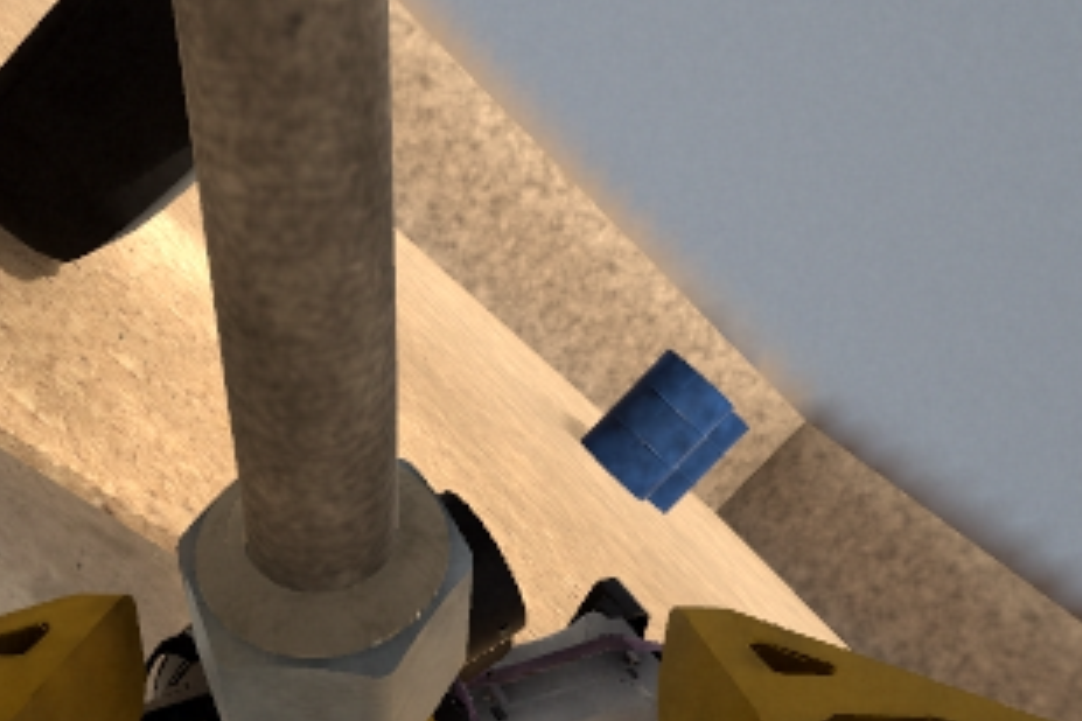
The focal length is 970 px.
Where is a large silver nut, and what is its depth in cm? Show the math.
Position in the image: (302, 694)
Endpoints: (196, 639), (468, 604)
Size in the image = √((468 − 196)² + (639 − 604)²) = 274 px
Physical size ≈ 2.7 cm
Distance from the camera = focal length × physical size ÷ size in the image = 970 × 2.7 ÷ 274 = 9.6 cm
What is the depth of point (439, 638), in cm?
9.6
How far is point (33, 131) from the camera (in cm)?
122.7
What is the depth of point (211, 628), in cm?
9.1
